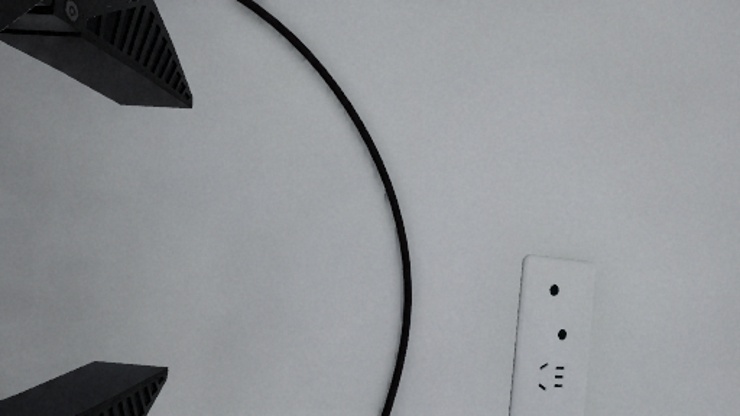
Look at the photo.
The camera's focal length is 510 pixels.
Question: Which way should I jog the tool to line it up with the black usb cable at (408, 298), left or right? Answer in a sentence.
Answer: With the gripper as reference, the black usb cable at (408, 298) sits to the right.

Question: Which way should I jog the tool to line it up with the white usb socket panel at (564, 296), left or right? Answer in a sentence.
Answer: With the gripper as reference, the white usb socket panel at (564, 296) sits to the right.

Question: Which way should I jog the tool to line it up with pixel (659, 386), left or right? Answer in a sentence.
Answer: With the gripper as reference, pixel (659, 386) sits to the right.

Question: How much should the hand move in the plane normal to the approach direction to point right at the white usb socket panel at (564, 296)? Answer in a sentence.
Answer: To center the white usb socket panel at (564, 296) on the tool axis, the gripper moves 21.2 cm to the right and 4.2 cm down.

